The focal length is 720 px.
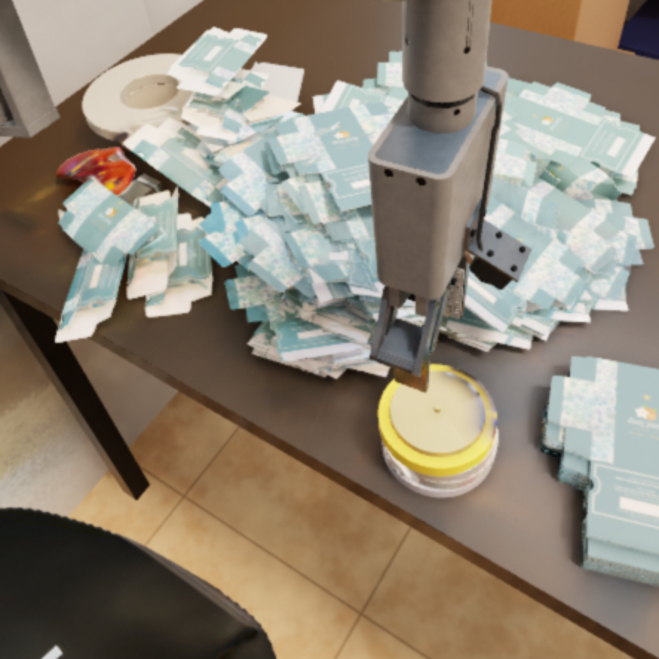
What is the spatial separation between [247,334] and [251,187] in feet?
0.508

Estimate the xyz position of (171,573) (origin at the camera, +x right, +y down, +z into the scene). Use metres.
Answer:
(-0.197, 0.301, 0.927)

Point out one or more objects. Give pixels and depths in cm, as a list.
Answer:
- flattened teal packaging (85, 296): 74.8 cm
- yellow tape roll (432, 426): 58.1 cm

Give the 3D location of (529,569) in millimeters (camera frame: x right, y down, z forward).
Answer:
(150, 179, 567)

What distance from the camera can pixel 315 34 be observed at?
3.449 ft

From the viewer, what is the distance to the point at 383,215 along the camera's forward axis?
0.372 metres

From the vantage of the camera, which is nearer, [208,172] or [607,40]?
[208,172]

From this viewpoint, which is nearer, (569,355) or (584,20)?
(569,355)

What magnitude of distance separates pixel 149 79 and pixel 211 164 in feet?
0.672

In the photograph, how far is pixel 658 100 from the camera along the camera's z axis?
35.20 inches

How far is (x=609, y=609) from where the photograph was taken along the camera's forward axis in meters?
0.547

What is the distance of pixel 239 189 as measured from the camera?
2.435ft

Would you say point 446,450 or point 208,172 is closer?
point 446,450

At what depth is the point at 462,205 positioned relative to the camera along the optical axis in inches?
14.92

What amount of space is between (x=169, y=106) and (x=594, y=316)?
21.50 inches

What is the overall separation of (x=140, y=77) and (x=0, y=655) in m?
0.721

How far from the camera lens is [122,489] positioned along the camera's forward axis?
146.3 cm

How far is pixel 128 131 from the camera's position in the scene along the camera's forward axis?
838 millimetres
